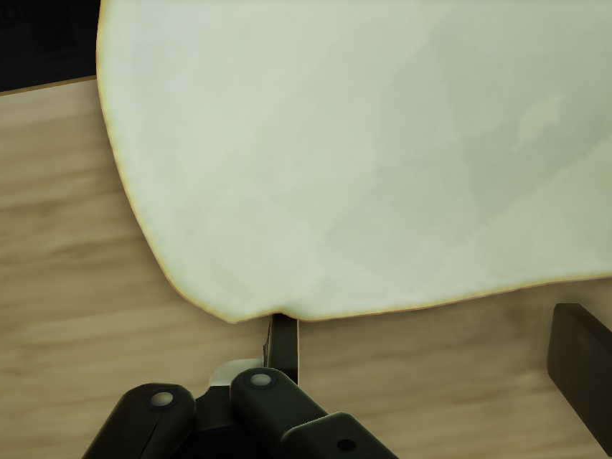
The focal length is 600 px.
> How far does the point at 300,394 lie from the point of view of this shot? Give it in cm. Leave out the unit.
11.1
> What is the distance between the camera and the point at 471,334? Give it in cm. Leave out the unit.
17.2
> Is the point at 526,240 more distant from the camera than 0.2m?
no
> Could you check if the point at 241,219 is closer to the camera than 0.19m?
yes
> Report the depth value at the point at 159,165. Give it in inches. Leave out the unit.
5.3
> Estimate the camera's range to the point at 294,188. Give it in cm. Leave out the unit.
13.8
